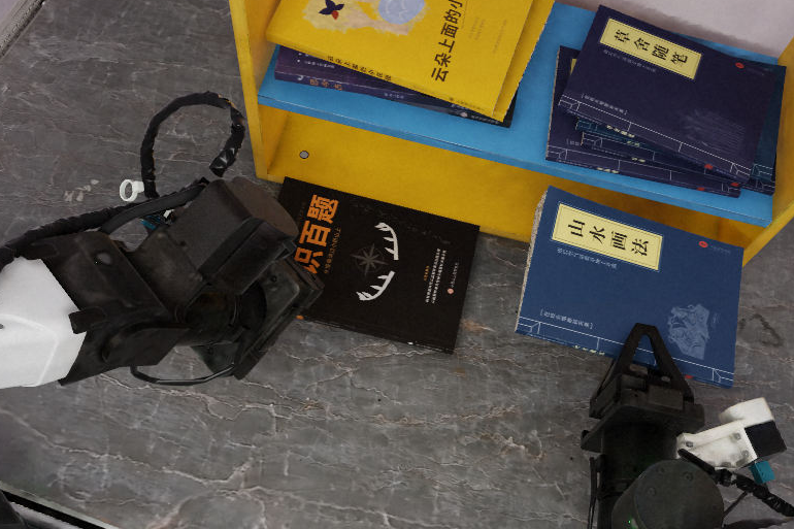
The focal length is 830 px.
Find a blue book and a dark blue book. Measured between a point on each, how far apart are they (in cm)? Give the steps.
Blue book: pixel (697, 293), depth ≈ 70.4 cm
Dark blue book: pixel (636, 92), depth ≈ 76.8 cm
Gap across the image ≈ 19.0 cm
Depth gap = 76.8 − 70.4 = 6.4 cm
Total distance = √(gap across the image² + depth gap²) = √(19.0² + 6.4²) = 20.0 cm
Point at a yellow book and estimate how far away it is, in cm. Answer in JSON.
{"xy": [453, 4], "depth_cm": 75.5}
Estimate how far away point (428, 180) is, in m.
0.89
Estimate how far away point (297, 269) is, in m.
0.67
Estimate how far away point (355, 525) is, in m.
0.74
